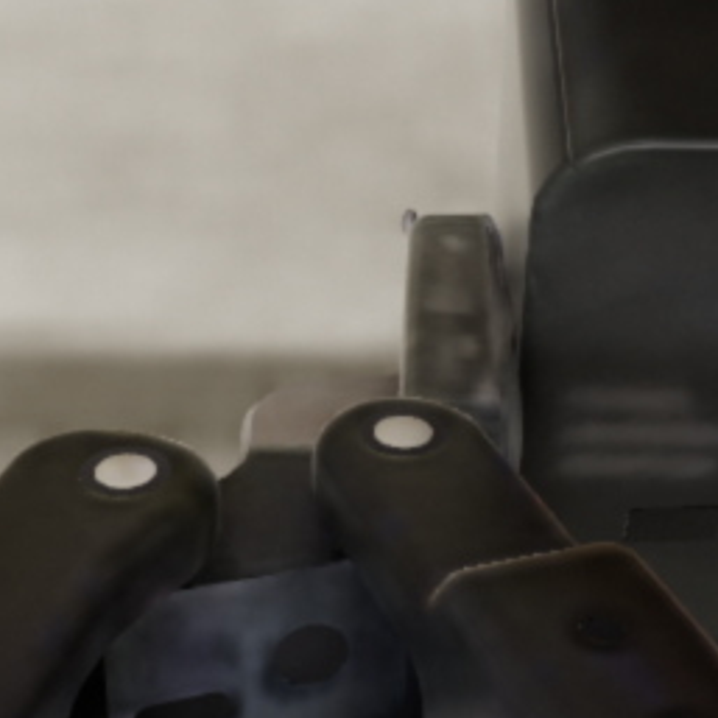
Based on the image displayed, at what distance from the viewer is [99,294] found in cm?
30.4

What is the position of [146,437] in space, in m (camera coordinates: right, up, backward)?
(-0.014, -0.005, -0.124)

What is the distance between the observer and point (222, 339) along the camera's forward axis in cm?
30.8

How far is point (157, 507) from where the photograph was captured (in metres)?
0.116

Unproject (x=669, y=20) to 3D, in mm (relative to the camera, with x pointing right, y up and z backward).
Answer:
(23, 25, -136)

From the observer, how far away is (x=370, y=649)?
12.6cm

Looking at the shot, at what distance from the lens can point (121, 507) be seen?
116 mm

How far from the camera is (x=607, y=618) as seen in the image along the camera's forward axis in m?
0.099

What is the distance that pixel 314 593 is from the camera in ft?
0.400

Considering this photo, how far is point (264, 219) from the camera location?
295 millimetres

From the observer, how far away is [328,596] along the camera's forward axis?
123 millimetres

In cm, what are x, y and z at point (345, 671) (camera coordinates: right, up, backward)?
(-0.1, -2.1, -12.6)
